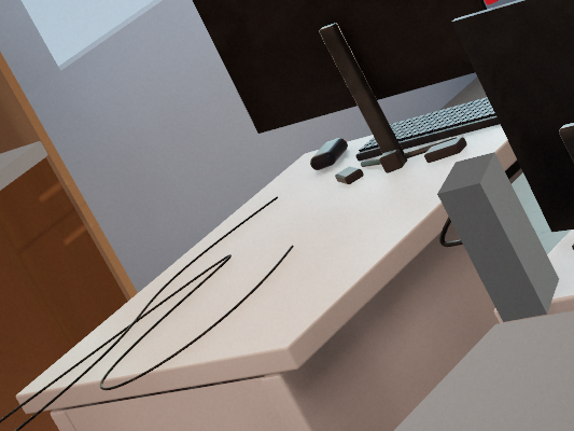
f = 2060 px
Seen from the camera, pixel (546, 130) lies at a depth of 2.97 metres.
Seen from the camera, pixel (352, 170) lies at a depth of 4.12 metres.
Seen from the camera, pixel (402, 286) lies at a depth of 3.65 metres.
